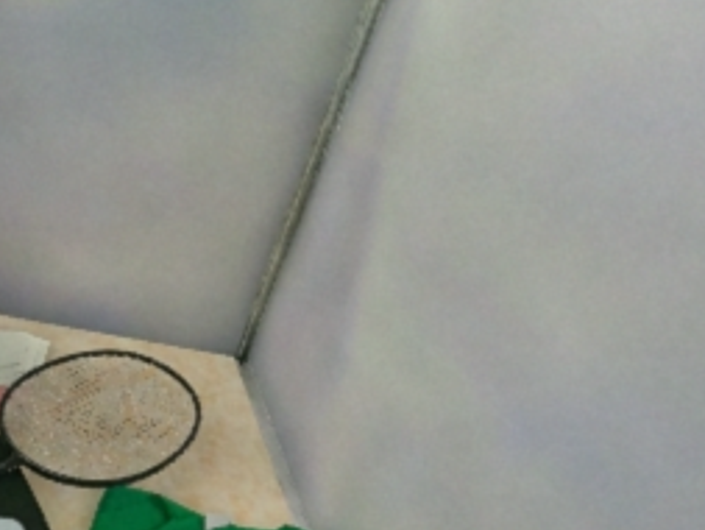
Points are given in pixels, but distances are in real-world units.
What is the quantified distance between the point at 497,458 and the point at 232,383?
1.624 feet

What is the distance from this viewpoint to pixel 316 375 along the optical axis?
76.3 centimetres

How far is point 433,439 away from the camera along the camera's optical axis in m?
0.544

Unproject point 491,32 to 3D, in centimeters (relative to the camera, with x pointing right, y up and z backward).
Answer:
(12.6, 22.6, -61.0)

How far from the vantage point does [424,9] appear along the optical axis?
736 millimetres

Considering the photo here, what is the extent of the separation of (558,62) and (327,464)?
1.549ft

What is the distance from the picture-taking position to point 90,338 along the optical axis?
2.683ft

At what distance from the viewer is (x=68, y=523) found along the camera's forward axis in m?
0.522

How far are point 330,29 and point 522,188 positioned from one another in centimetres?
46.7

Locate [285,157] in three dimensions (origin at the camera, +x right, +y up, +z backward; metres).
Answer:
(-0.113, 0.167, -0.909)

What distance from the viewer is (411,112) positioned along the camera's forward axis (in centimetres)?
70.8

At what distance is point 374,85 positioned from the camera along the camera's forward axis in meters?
0.808

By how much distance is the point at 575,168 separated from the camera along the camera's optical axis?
48.1cm

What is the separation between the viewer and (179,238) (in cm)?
89.7

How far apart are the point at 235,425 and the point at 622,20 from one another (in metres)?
0.614

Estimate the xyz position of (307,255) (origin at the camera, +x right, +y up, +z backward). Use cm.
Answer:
(-7.6, 1.4, -87.3)
